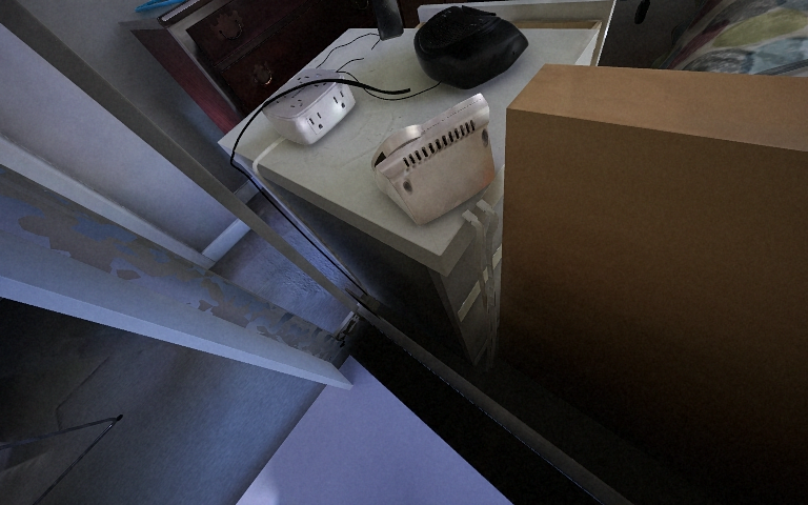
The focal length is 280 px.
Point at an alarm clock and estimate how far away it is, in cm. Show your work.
Location: (463, 162)
Endpoints: (383, 191), (489, 138)
Size in the image = √((489 - 383)² + (191 - 138)²) = 119 px
Actual size ≈ 10.5 cm
Distance from the camera = focal length × actual size / size in the image = 280 × 10.5 / 119 = 24.7 cm
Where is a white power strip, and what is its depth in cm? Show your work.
Location: (298, 121)
Endpoints: (297, 89), (329, 131)
Size in the image = √((329 - 297)² + (131 - 89)²) = 53 px
Actual size ≈ 7.2 cm
Distance from the camera = focal length × actual size / size in the image = 280 × 7.2 / 53 = 38.0 cm
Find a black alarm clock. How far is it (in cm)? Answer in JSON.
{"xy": [442, 52], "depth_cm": 32.0}
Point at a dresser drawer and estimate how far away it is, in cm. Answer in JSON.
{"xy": [244, 25], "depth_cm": 87.1}
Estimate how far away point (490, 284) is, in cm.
37.2
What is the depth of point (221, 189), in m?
0.457
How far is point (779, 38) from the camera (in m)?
0.523
